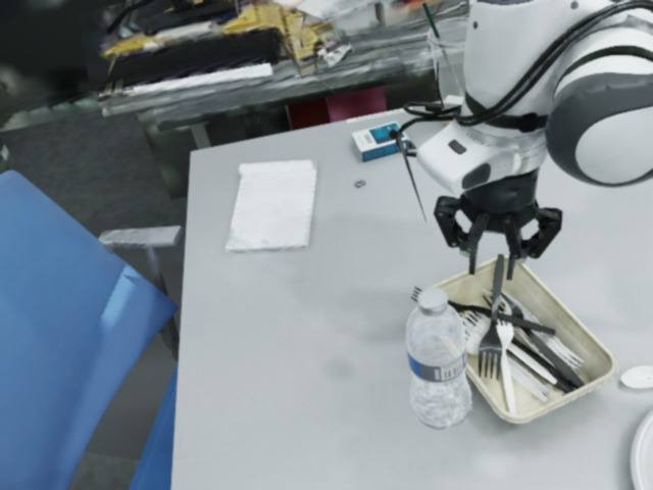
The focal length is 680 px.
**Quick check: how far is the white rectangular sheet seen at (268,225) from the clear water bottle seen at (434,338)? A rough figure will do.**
Roughly 47 cm.

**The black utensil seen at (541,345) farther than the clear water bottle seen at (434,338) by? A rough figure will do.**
Roughly 15 cm.

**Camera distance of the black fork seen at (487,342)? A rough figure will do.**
Roughly 83 cm.

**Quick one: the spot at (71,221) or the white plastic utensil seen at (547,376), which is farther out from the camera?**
The spot at (71,221).

